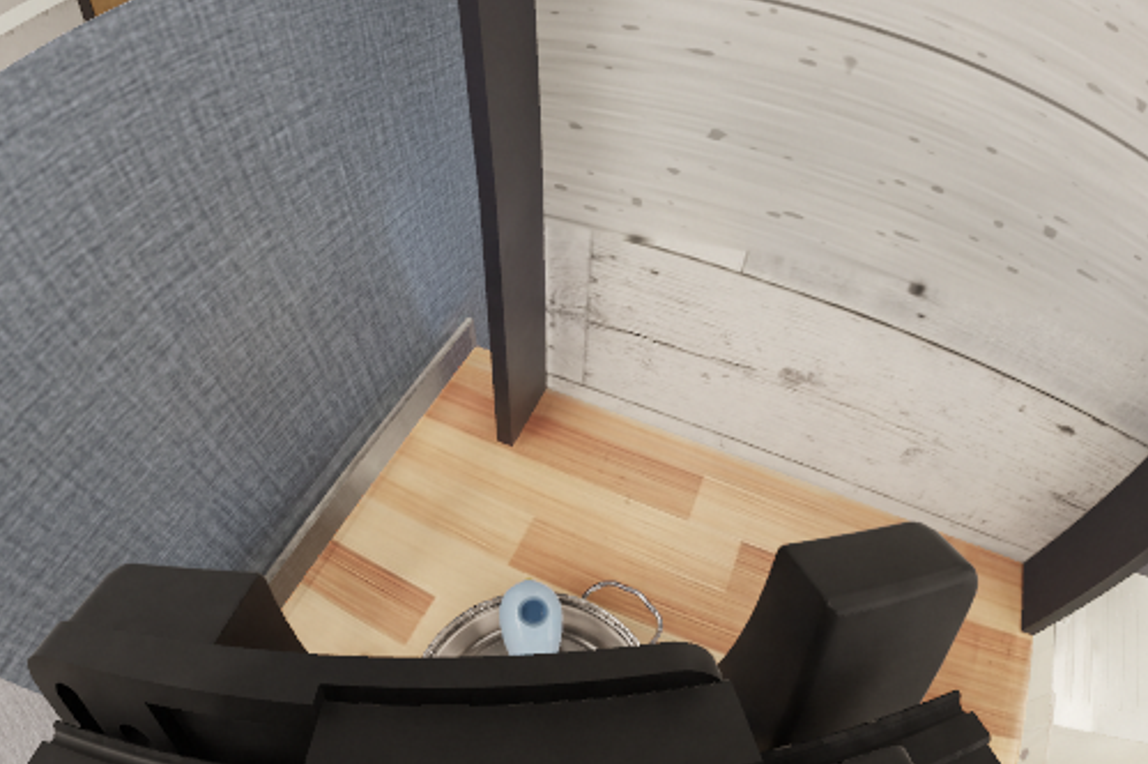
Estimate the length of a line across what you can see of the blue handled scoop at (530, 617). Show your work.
Physical span ≈ 2.4 cm
Edge pixels: (499, 617), (560, 617)
Span in pixels = 560 - 499 = 61 px
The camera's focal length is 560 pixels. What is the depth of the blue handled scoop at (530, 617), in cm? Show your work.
Depth = focal length · physical span / span in pixels = 560 · 2.4 / 61 = 22.0 cm
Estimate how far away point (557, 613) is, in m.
0.207
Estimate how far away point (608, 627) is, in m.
0.217
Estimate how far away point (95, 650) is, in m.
0.035
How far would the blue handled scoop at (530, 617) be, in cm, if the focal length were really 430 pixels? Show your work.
Depth = focal length · physical span / span in pixels = 430 · 2.4 / 61 = 16.9 cm
